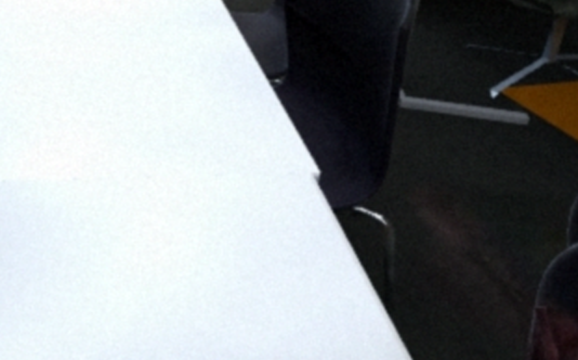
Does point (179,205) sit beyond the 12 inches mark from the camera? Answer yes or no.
yes
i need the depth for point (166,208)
21.9 inches
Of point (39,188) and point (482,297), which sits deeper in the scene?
point (482,297)
